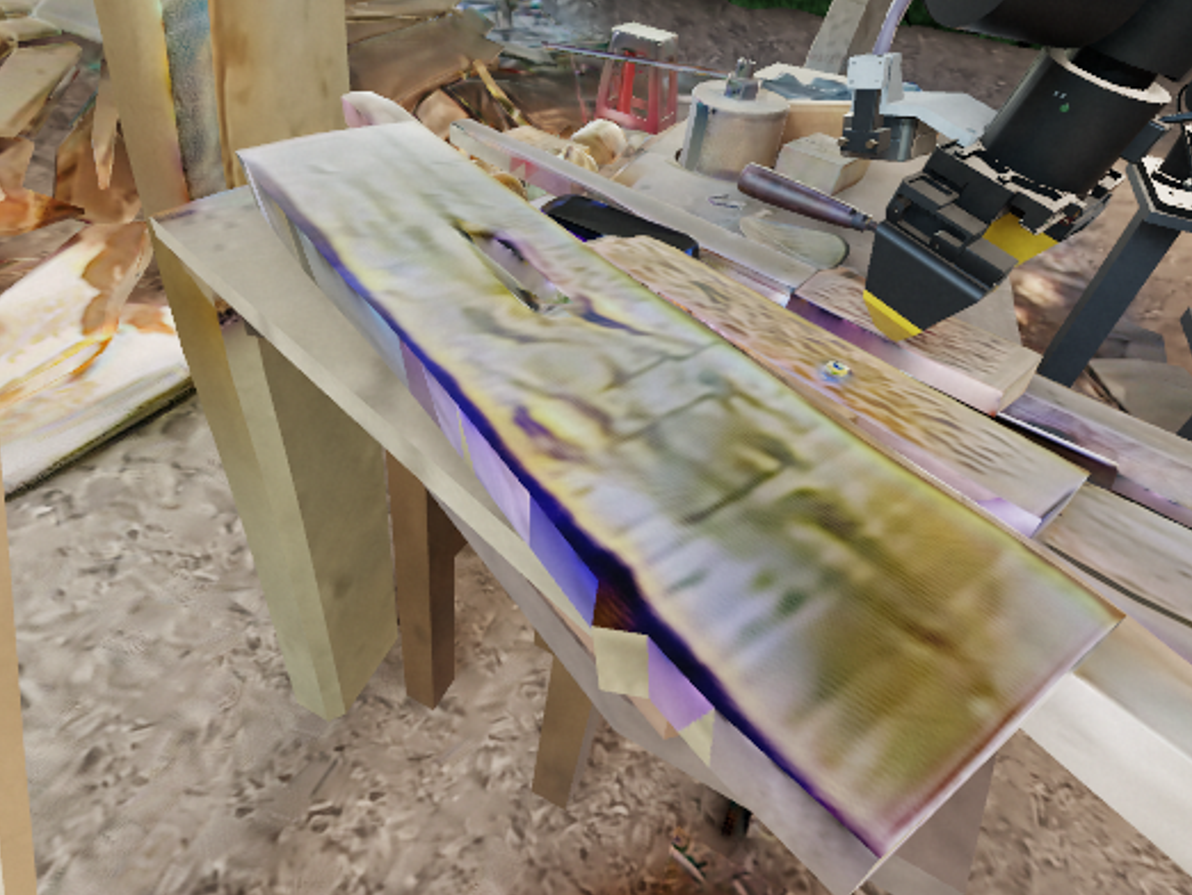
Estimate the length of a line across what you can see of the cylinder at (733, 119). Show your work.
Actual span ~ 9.7 cm
Opposite edges: (690, 109), (783, 132)
Span in the image = sqrt((783 - 690)**2 + (132 - 109)**2) = 96 px
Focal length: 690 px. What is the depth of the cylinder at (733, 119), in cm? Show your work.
Distance = focal length * actual span / span in the image = 690 * 9.7 / 96 = 69.7 cm
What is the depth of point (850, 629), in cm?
18.3
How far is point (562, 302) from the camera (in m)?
0.305
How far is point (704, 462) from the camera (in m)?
0.228
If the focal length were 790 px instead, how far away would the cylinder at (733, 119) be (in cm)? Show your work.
Distance = focal length * actual span / span in the image = 790 * 9.7 / 96 = 79.8 cm
